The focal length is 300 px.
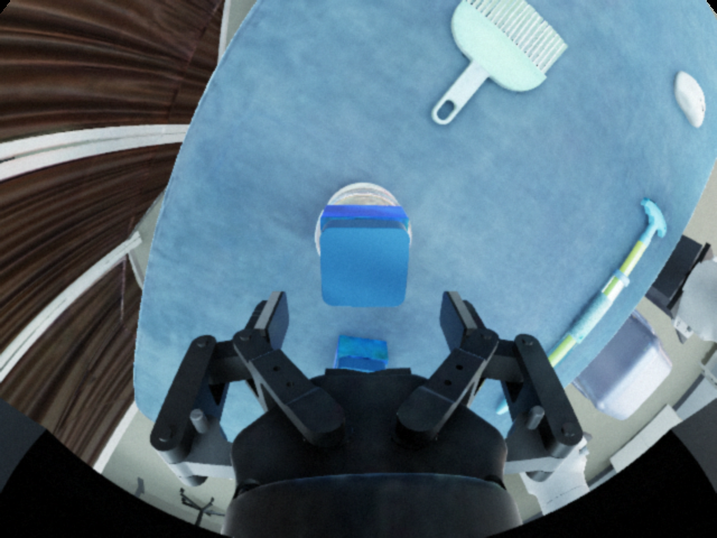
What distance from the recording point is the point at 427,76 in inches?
9.93

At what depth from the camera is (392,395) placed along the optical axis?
0.304 feet

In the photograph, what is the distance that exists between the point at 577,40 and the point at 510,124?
0.158m

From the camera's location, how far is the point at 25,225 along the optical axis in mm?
285

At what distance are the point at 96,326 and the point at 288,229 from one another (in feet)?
2.575

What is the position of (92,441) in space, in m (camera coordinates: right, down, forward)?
(-0.865, 0.559, 0.597)

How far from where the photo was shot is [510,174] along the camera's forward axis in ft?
0.956

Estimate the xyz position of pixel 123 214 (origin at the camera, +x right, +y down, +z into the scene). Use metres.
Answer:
(-0.701, -0.162, 0.706)

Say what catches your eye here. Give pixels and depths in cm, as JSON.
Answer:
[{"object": "pale green hand brush", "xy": [482, 52], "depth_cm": 22.8}, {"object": "blue cube", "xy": [350, 233], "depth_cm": 19.2}, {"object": "long yellow-green rod", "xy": [651, 210], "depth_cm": 28.2}]

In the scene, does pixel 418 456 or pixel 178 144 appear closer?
pixel 418 456

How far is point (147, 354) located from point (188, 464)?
0.461 metres

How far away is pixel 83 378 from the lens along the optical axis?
587 millimetres

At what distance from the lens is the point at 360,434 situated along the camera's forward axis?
0.258 feet

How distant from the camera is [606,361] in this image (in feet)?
1.598

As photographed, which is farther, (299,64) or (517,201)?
(517,201)

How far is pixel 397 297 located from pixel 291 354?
0.238 m

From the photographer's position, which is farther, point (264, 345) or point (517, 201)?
point (517, 201)

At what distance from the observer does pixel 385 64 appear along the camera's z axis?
0.248 meters
